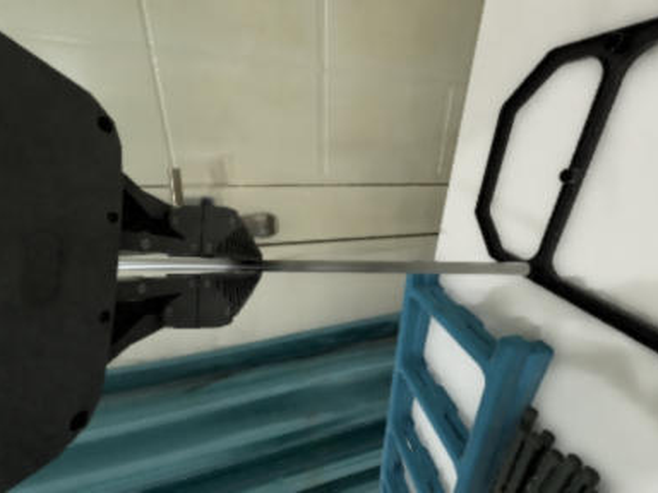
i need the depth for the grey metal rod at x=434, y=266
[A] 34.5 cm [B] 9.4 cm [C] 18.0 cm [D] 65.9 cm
C
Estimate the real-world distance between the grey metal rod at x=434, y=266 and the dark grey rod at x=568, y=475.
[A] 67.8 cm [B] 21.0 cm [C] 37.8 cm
B
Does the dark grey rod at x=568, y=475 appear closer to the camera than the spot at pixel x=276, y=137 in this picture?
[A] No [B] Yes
B
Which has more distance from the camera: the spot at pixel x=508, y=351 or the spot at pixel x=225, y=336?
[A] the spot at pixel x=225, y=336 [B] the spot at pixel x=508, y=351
A
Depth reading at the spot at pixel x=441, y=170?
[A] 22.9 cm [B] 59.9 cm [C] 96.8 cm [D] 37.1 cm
B
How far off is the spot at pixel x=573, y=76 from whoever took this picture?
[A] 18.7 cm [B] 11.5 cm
A
